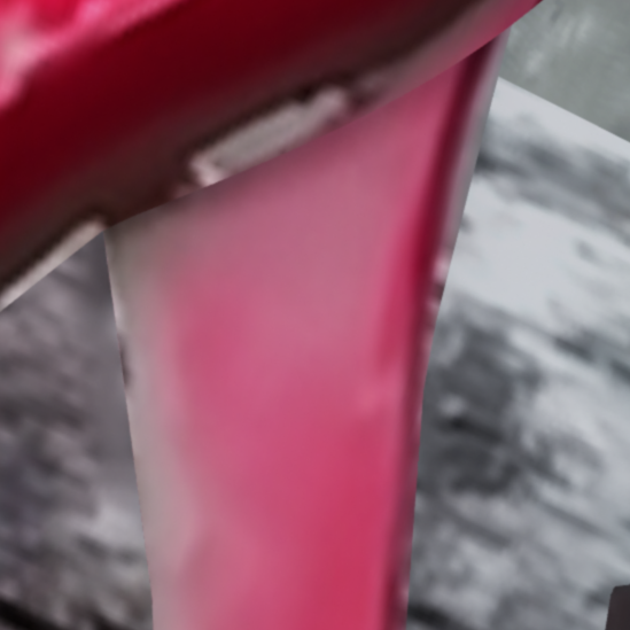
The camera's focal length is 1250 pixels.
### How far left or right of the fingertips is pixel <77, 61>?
23 mm to the left.

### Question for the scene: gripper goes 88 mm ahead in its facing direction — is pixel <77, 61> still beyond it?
No.

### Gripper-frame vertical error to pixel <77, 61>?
30 mm up.

